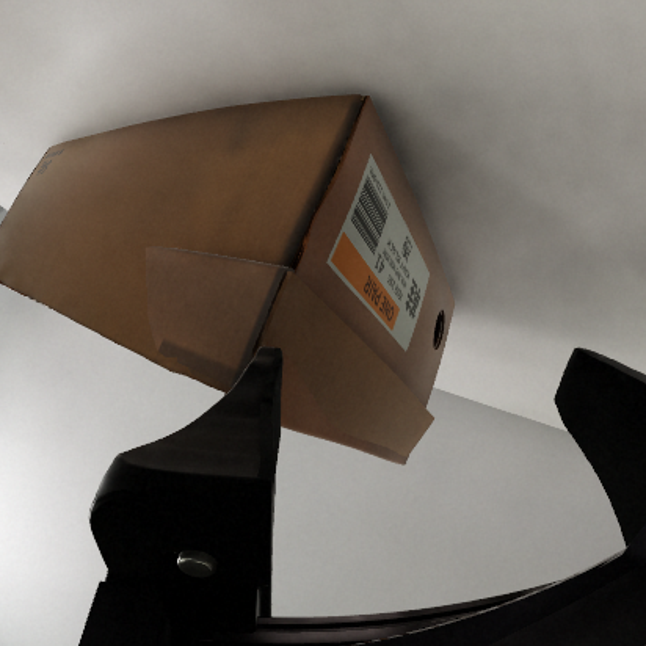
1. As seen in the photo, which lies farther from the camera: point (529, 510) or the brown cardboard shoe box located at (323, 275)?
Point (529, 510) sits farther back.
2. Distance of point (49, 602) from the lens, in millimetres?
I'd say 688 millimetres.
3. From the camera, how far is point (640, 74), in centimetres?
I'd estimate 9.1 centimetres.
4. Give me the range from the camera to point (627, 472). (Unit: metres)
The camera is 0.094 metres from point (627, 472).
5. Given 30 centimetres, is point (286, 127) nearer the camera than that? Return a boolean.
true
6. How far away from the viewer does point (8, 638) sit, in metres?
The camera is 0.666 metres from point (8, 638).
